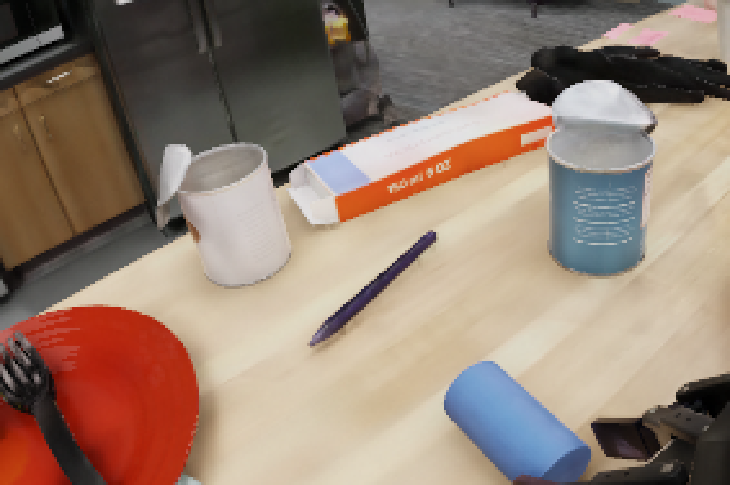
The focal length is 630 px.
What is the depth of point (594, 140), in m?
0.442
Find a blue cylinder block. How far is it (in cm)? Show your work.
Position in the image: (483, 385)
Edges: (489, 459), (540, 402)
Size in the image = √((540 − 489)² + (459 − 402)²) = 76 px
Actual size ≈ 3.8 cm
Depth = focal length × actual size / size in the image = 630 × 3.8 / 76 = 31.5 cm
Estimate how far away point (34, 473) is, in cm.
35.0
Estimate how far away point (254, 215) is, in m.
0.457
